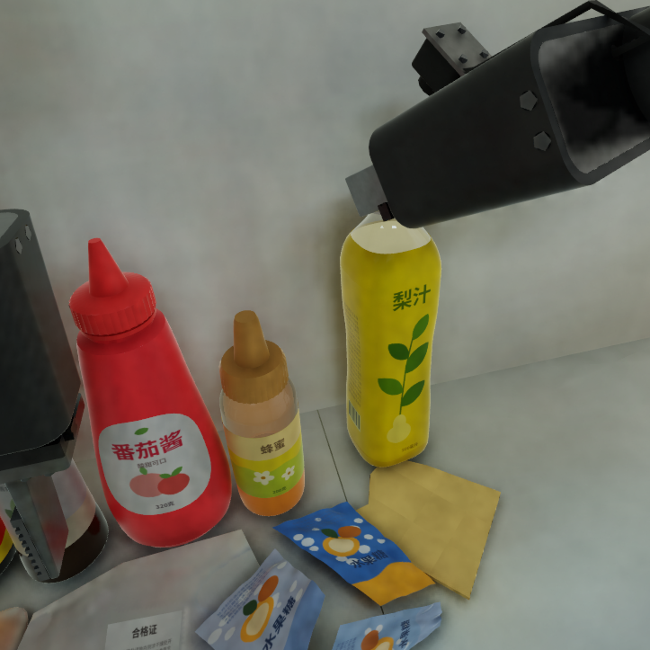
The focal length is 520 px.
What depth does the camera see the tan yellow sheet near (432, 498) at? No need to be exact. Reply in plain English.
36 centimetres, roughly.
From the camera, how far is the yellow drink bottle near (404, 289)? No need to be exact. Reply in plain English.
About 30 centimetres.
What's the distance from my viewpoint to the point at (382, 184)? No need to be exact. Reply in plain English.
That's 19 centimetres.
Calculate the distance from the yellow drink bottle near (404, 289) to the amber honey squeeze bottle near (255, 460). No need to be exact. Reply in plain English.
approx 14 centimetres
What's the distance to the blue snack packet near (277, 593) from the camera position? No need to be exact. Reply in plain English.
The depth is 29 centimetres.
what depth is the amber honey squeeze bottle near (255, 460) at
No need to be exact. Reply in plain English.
It's roughly 33 centimetres from the lens.
